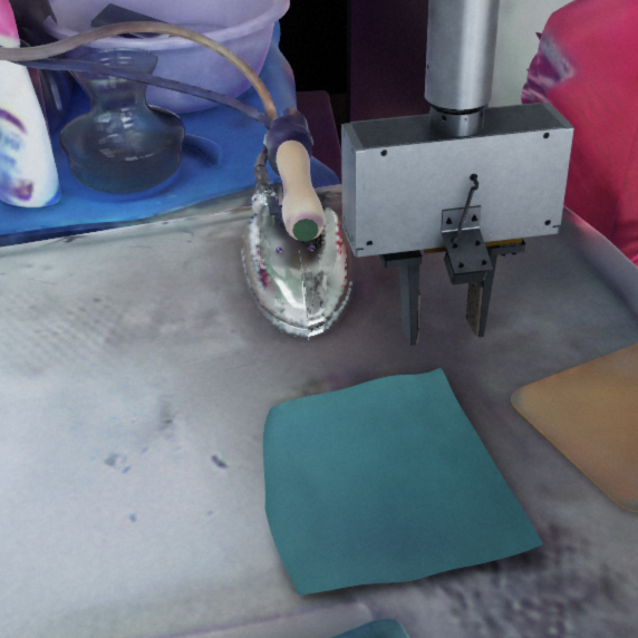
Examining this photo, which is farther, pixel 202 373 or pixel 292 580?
pixel 202 373

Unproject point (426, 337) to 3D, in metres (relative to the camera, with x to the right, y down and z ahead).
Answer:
(0.099, 0.016, 0.884)

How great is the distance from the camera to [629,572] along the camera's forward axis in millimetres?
669

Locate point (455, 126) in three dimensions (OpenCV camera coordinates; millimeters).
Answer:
(89, -126, 616)

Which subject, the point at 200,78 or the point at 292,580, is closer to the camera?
the point at 292,580

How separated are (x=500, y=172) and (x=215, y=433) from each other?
31.7cm

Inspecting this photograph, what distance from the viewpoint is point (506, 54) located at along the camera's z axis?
2.52m

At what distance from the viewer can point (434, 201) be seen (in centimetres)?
64.1

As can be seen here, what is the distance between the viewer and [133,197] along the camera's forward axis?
1162 mm

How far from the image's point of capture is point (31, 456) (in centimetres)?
76.0

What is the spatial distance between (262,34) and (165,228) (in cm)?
44.5

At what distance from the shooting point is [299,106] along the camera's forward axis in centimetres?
226.6

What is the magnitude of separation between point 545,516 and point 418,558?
105 mm

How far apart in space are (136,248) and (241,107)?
0.21 meters

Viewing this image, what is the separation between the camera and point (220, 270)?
0.98 metres

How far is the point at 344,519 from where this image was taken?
0.70m

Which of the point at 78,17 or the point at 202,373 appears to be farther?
the point at 78,17
